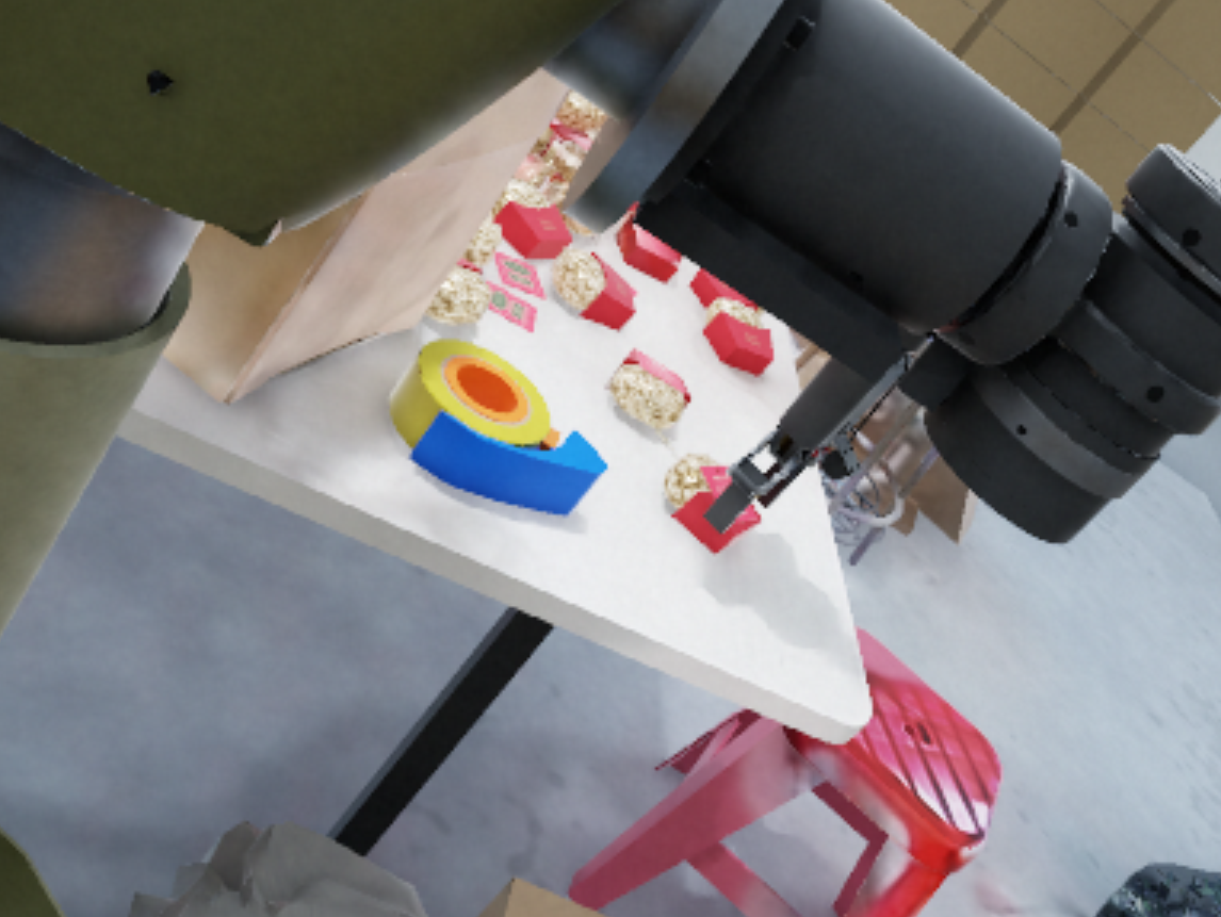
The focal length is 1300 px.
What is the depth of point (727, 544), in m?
1.129
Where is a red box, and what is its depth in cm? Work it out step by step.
Pixel: (589, 289)
Endpoints: (559, 254), (627, 322)
Size in the image = sqrt((627 - 559)^2 + (322 - 254)^2) = 96 px
Real size: about 9.6 cm
Distance from the camera = focal length * real size / size in the image = 1300 * 9.6 / 96 = 130.0 cm
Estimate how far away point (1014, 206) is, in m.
0.462
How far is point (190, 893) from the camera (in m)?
1.188
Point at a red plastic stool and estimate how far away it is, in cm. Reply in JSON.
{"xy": [759, 762], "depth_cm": 161.8}
